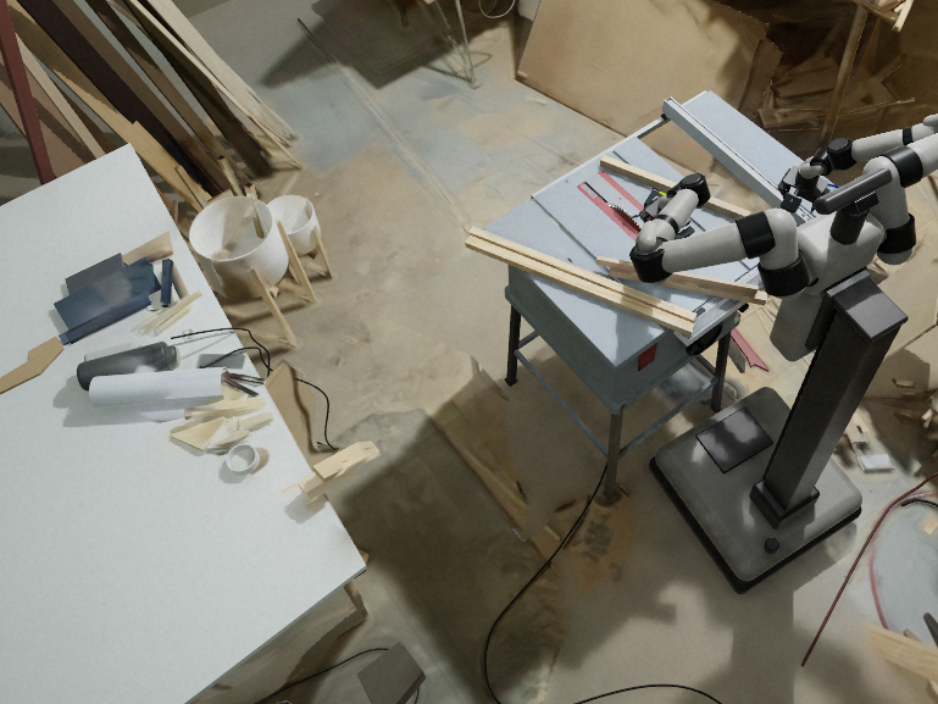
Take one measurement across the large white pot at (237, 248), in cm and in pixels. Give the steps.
Real span ~ 50.4 cm
Edges: (220, 200), (282, 330)
Span in pixels = sqrt((282 - 220)**2 + (330 - 200)**2) = 144 px
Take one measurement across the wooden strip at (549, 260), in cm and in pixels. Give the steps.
Real span ~ 65.0 cm
Edges: (469, 229), (695, 318)
Span in pixels = sqrt((695 - 469)**2 + (318 - 229)**2) = 243 px
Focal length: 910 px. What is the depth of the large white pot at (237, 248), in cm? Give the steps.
Distance from the camera = focal length * real span / span in pixels = 910 * 50.4 / 144 = 318.5 cm
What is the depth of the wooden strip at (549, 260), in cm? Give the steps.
Distance from the camera = focal length * real span / span in pixels = 910 * 65.0 / 243 = 243.4 cm
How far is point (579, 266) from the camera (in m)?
2.438
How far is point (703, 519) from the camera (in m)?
2.739
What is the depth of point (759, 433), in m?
2.885
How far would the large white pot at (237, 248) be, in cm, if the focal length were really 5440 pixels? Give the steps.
Distance from the camera = focal length * real span / span in pixels = 5440 * 50.4 / 144 = 1904.0 cm
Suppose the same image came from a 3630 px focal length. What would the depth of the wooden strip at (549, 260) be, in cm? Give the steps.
Distance from the camera = focal length * real span / span in pixels = 3630 * 65.0 / 243 = 971.0 cm
